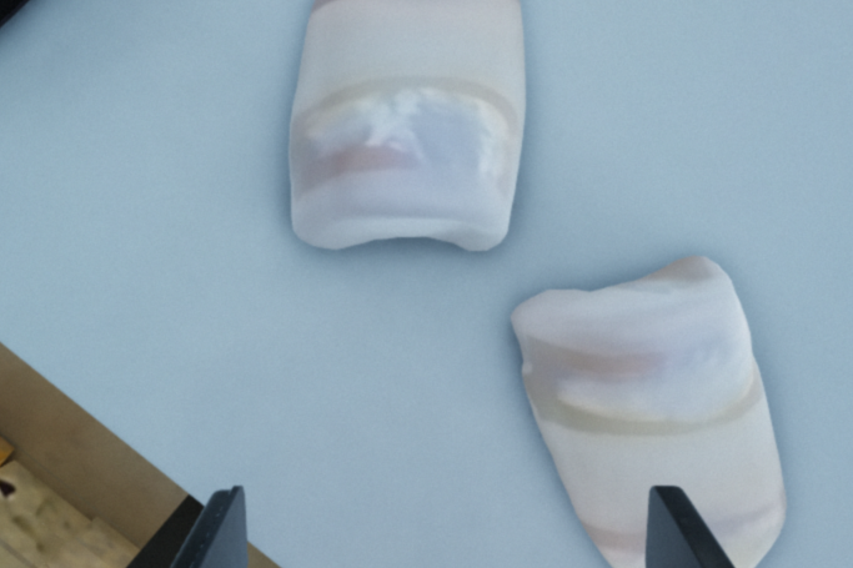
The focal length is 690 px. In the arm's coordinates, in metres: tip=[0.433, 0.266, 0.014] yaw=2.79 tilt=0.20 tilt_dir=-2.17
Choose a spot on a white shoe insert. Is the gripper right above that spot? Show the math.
White shoe insert: at (628, 382)
Spot straight below the gripper: (428, 418)
Gap right in the picture ≈ 0.058 m
Gap up in the picture ≈ 0.018 m
Picture right, in the arm's axes = (cos(yaw), sin(yaw)) = (cos(2.79), sin(2.79)) = (-0.939, 0.344)
Picture up, in the arm's axes = (-sin(yaw), cos(yaw)) = (-0.344, -0.939)
Move = gap right × picture right + gap up × picture up = 0.058 × (-0.939, 0.344) + 0.018 × (-0.344, -0.939) = (-0.061, 0.003) m
New position = tip + move = (0.433, 0.266) + (-0.061, 0.003) = (0.372, 0.269) m
Distance to move = √((-0.061)² + 0.003²) = 0.061 m
Lined up (within 0.02 m)? 0.061 ≥ 0.02, so no
